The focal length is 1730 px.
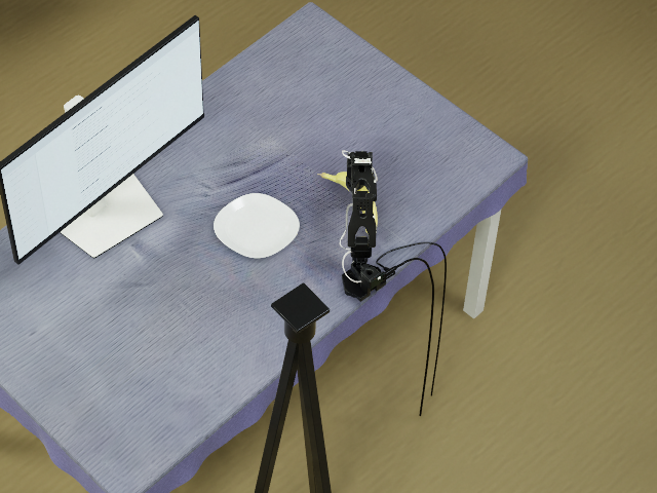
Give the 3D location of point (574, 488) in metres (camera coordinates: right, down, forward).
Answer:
(0.692, 0.680, 4.854)

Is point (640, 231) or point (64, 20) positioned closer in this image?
point (640, 231)

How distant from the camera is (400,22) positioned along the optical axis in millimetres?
5896

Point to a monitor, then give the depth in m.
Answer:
(84, 197), 4.214 m

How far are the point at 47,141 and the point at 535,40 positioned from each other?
238.6 cm

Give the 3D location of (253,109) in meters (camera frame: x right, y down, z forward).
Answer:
(-0.205, -0.372, 4.684)

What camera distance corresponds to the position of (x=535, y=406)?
5.009 meters

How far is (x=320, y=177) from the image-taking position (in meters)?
4.552

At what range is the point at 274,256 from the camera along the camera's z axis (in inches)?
173.09

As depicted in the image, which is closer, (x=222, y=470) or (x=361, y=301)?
(x=361, y=301)

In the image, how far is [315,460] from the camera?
159.77 inches

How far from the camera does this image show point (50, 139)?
3.950 meters

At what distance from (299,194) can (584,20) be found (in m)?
1.820

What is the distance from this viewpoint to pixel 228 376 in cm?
418.1

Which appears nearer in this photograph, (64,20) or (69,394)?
(69,394)

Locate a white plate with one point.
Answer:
(239, 222)

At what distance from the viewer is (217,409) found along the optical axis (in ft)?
13.536

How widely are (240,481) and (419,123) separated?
1.118 m

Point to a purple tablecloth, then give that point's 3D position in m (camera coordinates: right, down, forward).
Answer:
(247, 417), at (-0.196, 0.415, 4.191)

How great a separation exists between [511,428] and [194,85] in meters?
1.421
